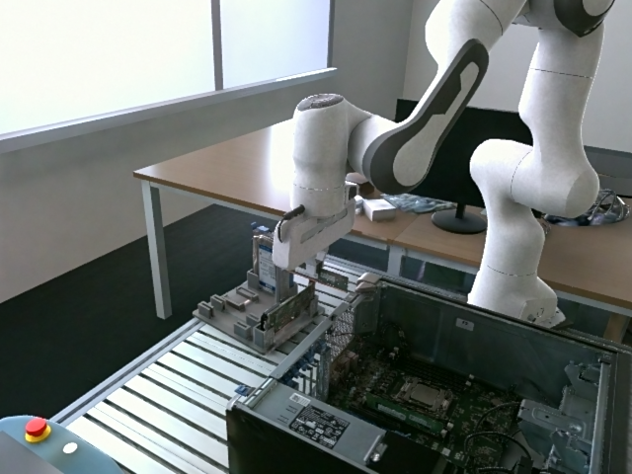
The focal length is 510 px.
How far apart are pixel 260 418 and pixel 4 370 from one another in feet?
6.48

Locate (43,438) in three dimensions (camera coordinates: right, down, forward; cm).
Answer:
(-40.7, 30.2, 75.9)

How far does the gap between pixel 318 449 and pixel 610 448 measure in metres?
0.35

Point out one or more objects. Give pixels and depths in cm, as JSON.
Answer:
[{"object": "expansion card", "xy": [284, 310], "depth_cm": 104.4}, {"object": "green ram module", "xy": [414, 418], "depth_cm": 81.8}, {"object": "grey parts holder", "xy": [231, 308], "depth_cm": 114.6}, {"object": "silver processor", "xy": [422, 390], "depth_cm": 89.8}, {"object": "small box", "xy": [374, 212], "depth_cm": 180.2}]

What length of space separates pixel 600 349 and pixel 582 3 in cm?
52.7

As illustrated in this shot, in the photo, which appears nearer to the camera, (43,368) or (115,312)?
(43,368)

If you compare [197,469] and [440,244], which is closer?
[197,469]

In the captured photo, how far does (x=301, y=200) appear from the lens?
0.80m

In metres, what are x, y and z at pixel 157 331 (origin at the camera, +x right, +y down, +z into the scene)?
(-0.756, 0.450, 2.422)

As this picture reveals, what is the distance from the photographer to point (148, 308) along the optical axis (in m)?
2.59

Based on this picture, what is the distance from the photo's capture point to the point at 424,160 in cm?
72.9

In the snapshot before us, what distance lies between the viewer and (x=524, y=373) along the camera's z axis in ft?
2.88

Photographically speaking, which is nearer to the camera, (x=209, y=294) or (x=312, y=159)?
(x=312, y=159)

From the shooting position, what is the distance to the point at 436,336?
37.26 inches

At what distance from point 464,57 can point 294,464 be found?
0.60 m

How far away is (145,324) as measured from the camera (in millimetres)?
2467

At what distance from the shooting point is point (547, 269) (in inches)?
60.79

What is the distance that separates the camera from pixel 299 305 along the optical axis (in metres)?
1.09
